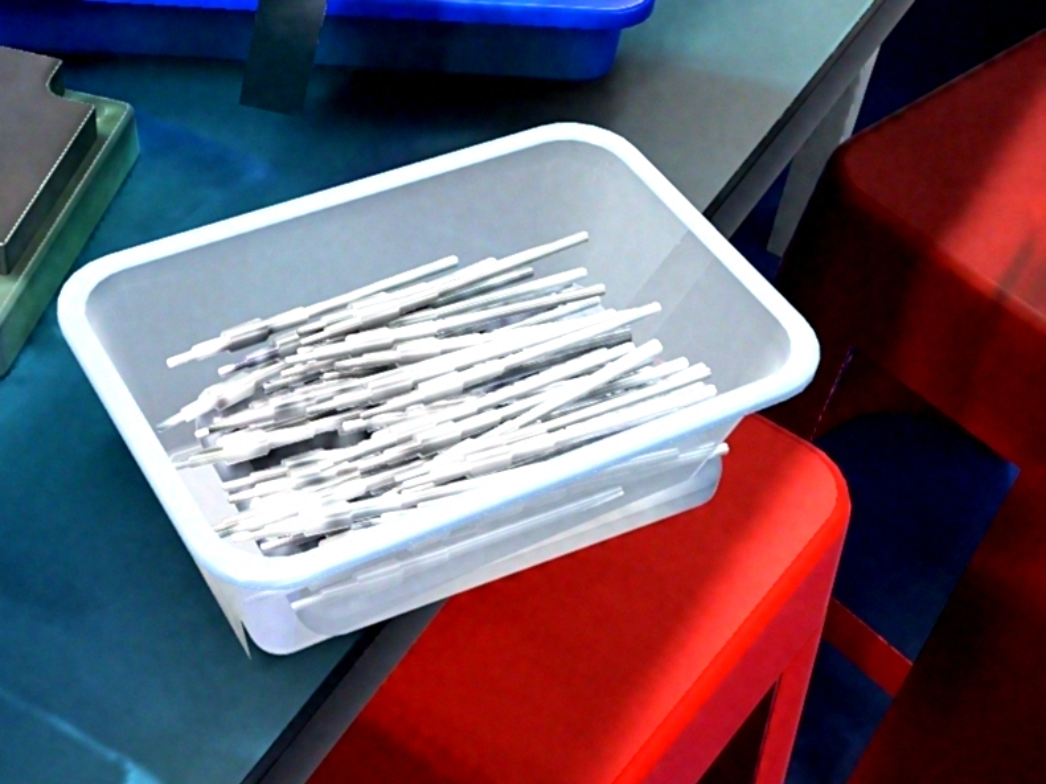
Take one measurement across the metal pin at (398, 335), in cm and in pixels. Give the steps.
Physical span ≈ 10.3 cm
Edges: (285, 362), (604, 288)
Span in the image = sqrt((604 - 285)^2 + (362 - 288)^2) = 327 px
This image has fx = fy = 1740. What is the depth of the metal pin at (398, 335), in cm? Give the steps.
Distance = focal length * physical span / span in the image = 1740 * 10.3 / 327 = 54.8 cm
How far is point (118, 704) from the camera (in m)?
0.475
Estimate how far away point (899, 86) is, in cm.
199.4
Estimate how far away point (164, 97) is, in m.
0.660
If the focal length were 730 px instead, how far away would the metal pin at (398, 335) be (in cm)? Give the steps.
Distance = focal length * physical span / span in the image = 730 * 10.3 / 327 = 23.0 cm
